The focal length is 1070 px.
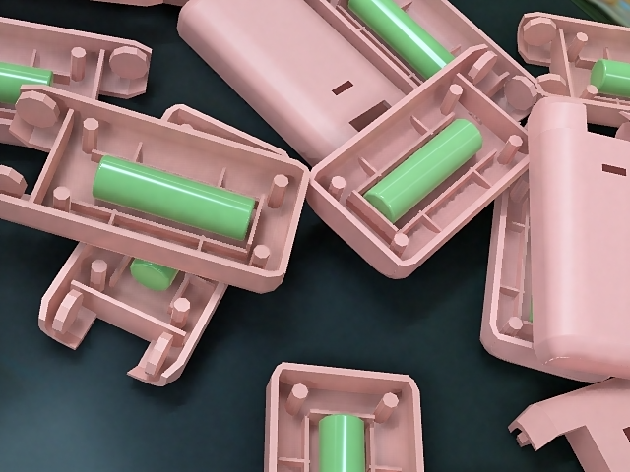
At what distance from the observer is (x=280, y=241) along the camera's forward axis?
1.116 feet

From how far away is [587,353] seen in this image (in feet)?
1.075

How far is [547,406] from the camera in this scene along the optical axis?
334 millimetres

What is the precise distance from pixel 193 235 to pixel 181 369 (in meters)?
0.042

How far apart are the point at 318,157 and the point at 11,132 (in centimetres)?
10.5

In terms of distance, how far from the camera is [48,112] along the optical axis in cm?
33.2

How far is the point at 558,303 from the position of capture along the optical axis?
33.2 centimetres

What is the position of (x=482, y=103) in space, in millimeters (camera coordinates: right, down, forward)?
(60, -47, 382)

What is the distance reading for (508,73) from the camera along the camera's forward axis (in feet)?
1.357

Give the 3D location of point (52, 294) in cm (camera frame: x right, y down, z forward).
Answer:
(-7.8, 1.7, 31.6)

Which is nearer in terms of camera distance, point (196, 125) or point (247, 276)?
point (247, 276)

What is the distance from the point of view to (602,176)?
1.158 ft

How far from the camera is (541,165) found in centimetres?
35.6

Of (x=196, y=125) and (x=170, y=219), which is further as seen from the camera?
(x=196, y=125)

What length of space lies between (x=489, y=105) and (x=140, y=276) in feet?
0.455

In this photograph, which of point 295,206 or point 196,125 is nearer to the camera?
point 295,206

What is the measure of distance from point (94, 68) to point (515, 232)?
162 mm

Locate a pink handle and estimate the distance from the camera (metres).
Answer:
(198, 174), 0.347 metres
